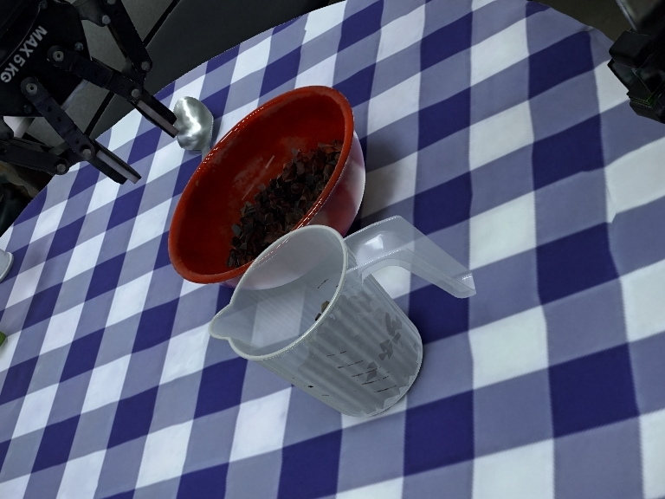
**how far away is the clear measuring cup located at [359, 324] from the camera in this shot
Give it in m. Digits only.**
0.503

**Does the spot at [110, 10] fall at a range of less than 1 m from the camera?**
Yes.

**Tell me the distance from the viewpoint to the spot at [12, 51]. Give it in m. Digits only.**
0.569

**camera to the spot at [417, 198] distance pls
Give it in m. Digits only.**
0.634

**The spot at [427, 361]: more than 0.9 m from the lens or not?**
No.

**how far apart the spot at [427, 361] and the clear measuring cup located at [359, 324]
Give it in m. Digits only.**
0.063

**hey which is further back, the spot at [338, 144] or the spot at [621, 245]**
spot at [338, 144]

